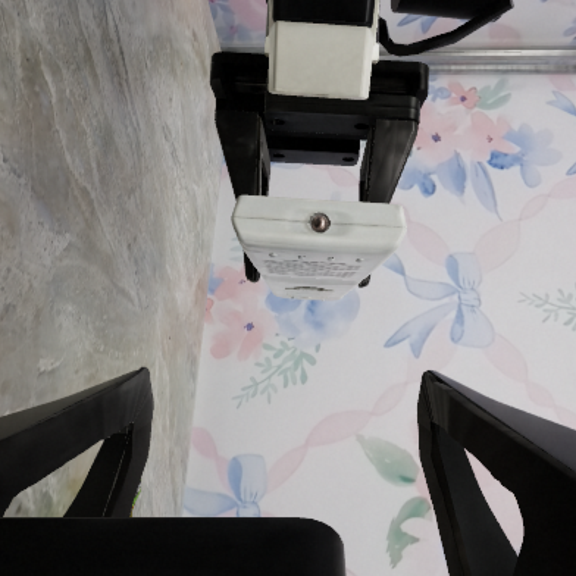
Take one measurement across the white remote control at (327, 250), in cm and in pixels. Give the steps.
True span ≈ 4.2 cm
Endpoints: (241, 245), (392, 254)
Span in the image = √((392 - 241)² + (254 - 245)²) = 151 px
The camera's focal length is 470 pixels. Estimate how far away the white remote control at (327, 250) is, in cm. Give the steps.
Distance from the camera = focal length · true span / span in the image = 470 · 4.2 / 151 = 13.1 cm
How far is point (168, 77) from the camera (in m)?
0.475
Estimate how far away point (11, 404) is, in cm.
25.0
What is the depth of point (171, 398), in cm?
50.3
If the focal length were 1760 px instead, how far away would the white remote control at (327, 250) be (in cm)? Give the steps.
Distance from the camera = focal length · true span / span in the image = 1760 · 4.2 / 151 = 49.0 cm
